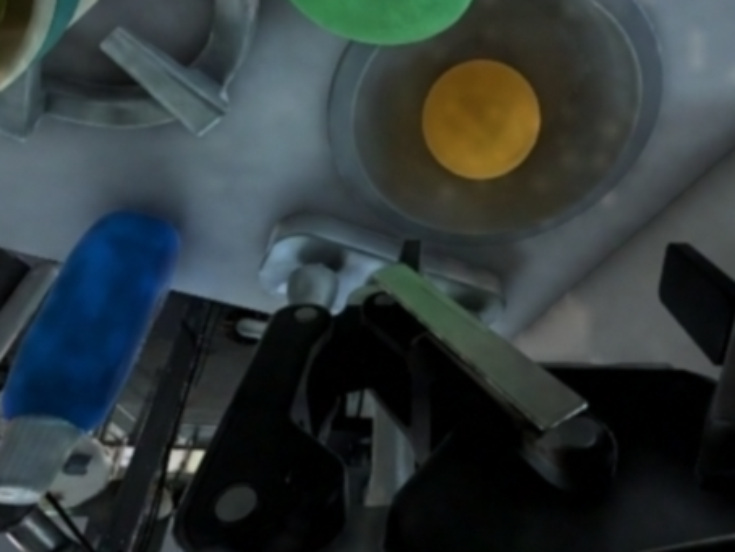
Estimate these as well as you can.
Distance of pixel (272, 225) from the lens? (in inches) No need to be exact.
Somewhere near 11 inches.
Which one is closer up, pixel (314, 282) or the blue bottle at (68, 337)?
The blue bottle at (68, 337) is in front.
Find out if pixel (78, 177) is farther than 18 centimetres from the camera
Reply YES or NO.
YES.
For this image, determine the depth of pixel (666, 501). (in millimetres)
68 millimetres, roughly.
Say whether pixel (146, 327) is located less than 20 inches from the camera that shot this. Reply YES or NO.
YES.
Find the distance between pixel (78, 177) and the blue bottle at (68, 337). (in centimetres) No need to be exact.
They're about 8 centimetres apart.
